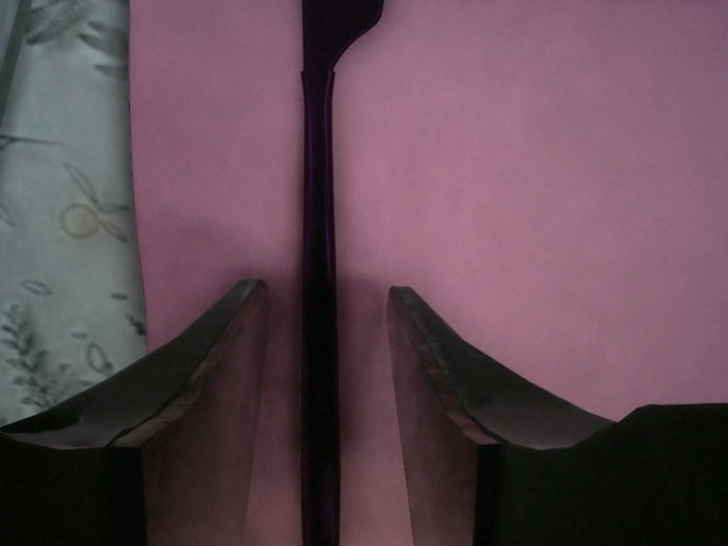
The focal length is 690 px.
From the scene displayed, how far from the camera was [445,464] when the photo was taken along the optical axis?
0.09 metres

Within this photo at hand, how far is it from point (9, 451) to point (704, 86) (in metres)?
0.17

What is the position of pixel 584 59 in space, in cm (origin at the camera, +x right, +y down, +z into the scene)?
(5.2, -5.0, 16.2)

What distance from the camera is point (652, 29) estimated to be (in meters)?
0.16

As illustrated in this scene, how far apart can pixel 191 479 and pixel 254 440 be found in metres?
0.05

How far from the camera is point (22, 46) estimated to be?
0.16 metres

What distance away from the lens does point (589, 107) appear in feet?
0.54

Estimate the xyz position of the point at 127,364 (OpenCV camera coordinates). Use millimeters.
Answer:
(-57, 22, 167)

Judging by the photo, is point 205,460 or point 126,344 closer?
point 205,460

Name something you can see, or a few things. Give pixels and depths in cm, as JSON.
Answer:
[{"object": "dark purple knife", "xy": [319, 28], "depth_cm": 15.6}]

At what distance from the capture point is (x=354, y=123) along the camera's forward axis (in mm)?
161

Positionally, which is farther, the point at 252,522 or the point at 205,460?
the point at 252,522

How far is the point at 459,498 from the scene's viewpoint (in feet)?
0.26

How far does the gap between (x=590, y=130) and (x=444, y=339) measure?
8.1cm

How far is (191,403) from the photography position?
8.5 cm

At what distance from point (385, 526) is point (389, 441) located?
0.02 metres

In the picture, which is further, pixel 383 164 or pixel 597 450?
pixel 383 164

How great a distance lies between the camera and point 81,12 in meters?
0.16
